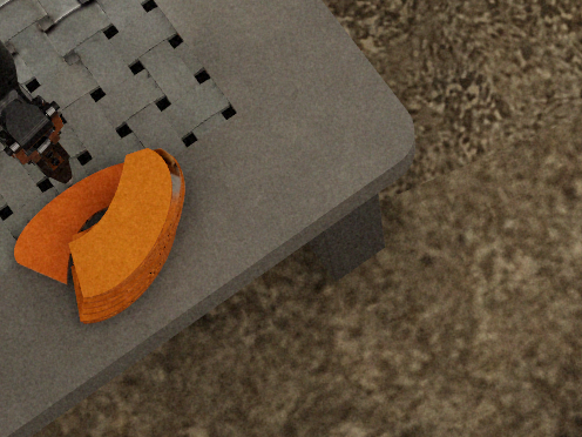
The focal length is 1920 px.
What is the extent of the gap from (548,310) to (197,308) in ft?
1.485

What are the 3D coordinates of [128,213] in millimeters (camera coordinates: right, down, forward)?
(-109, -4, 1284)

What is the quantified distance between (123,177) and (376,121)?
0.183 metres

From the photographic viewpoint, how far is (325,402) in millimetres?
1670

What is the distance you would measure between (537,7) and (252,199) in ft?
1.690

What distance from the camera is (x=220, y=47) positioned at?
4.460ft

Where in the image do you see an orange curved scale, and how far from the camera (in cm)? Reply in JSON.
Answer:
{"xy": [174, 176], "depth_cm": 129.2}

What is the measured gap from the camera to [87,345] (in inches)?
51.72

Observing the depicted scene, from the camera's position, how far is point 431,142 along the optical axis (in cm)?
172.0

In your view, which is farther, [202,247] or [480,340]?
[480,340]

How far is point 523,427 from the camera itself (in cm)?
165.2

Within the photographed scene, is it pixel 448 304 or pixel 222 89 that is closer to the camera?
pixel 222 89

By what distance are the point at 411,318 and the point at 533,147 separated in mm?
190

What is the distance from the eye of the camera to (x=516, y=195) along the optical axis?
1.702 m

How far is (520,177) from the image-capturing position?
67.16 inches

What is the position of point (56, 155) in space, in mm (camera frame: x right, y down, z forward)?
(-152, -41, 1243)

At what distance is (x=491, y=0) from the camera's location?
174.9cm

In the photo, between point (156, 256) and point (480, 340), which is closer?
point (156, 256)
